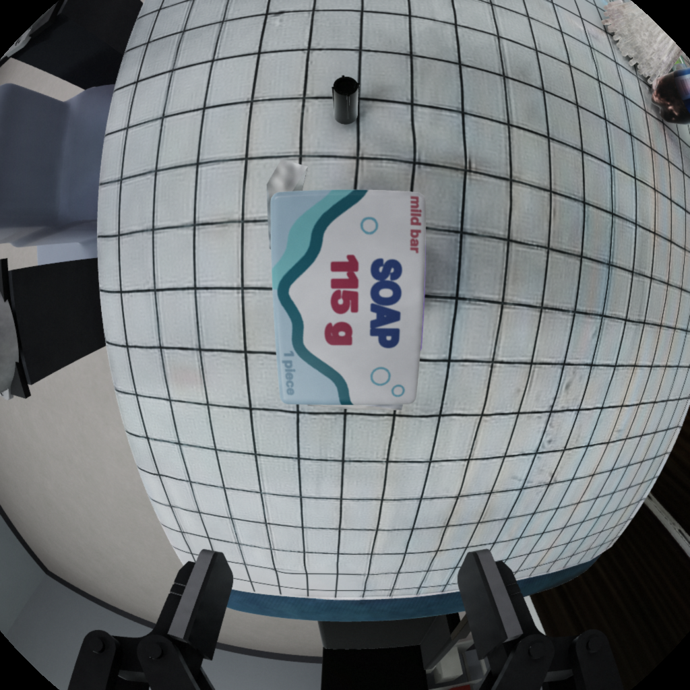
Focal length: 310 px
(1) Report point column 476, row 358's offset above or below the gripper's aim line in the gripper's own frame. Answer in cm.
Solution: up by 2.8
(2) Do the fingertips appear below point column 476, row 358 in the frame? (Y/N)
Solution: Y
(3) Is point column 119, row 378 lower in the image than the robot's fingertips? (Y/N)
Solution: N
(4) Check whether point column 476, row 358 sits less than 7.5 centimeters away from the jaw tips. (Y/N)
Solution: N
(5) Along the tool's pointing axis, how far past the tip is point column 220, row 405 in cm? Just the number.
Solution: 14.1
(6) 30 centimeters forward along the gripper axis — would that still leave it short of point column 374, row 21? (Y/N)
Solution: N
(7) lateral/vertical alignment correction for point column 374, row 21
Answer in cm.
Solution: right by 2.3 / up by 29.5
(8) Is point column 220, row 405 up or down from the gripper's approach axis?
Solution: down
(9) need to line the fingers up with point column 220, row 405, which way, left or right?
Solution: left
